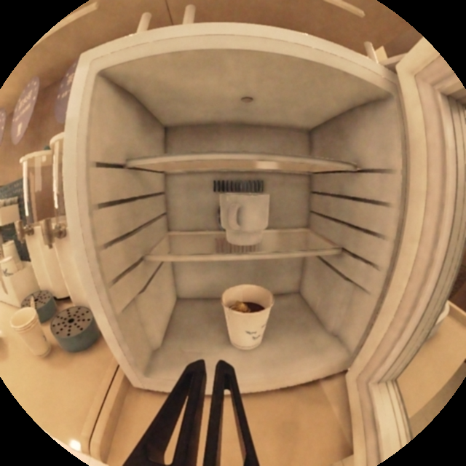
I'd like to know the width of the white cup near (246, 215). ~6.8 cm
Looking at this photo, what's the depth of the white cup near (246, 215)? ~25.0 cm
